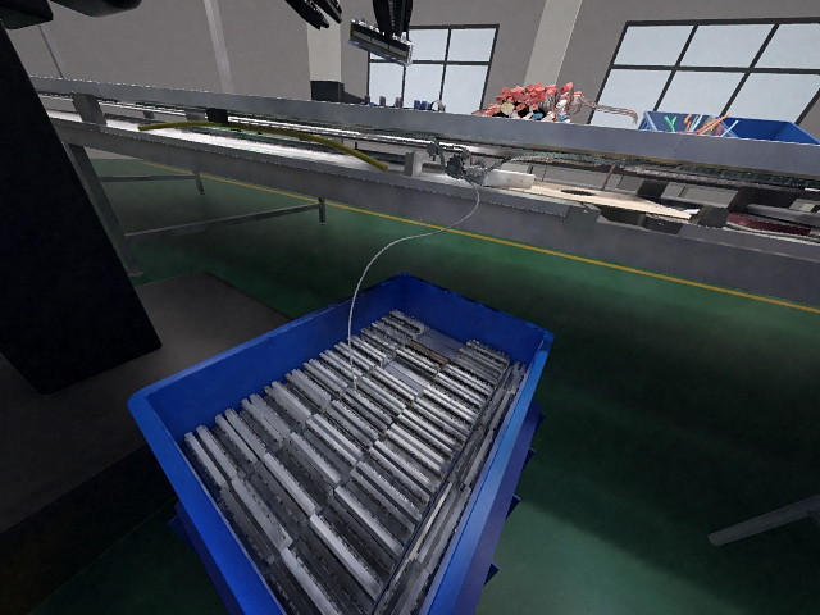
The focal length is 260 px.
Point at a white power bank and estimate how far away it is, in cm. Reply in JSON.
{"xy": [506, 180], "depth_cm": 54.4}
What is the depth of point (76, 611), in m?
0.407
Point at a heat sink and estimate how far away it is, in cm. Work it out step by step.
Position in the image: (378, 45)
Endpoints: (350, 28), (412, 54)
Size in the image = √((412 − 350)² + (54 − 28)²) = 67 px
True size ≈ 11.5 cm
Depth = focal length × true size ÷ size in the image = 260 × 11.5 ÷ 67 = 44.6 cm
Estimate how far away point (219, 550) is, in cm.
21.9
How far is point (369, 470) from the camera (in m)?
0.380
